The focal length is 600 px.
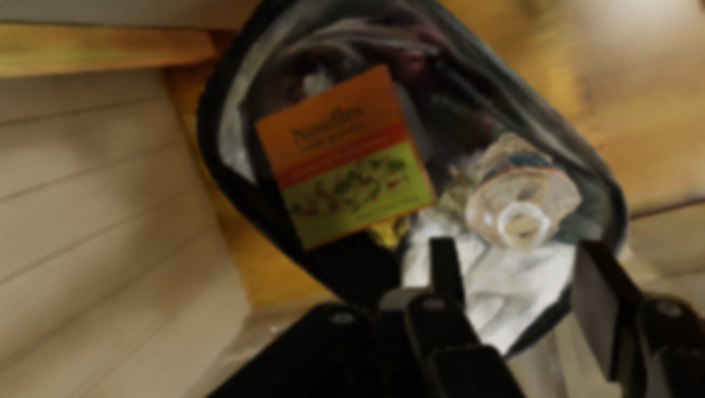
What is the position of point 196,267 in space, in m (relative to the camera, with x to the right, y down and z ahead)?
(-0.263, 0.119, 1.054)

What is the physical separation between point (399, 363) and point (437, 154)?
0.520 meters

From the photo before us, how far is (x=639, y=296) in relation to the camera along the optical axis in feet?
0.422

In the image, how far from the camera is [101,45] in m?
0.777

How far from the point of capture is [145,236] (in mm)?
946

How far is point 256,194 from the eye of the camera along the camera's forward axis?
0.532 m

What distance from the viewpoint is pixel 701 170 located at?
37.25 inches

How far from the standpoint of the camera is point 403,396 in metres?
0.120

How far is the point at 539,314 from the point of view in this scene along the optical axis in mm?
509

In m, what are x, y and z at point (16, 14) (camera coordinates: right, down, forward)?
(-0.215, -0.119, 0.407)

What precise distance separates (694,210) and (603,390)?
48.5 cm

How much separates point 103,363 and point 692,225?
842mm

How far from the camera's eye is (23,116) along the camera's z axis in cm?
78.4

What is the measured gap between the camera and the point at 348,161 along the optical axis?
489 mm

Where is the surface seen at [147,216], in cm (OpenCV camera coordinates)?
(-31.5, 2.8, 96.5)
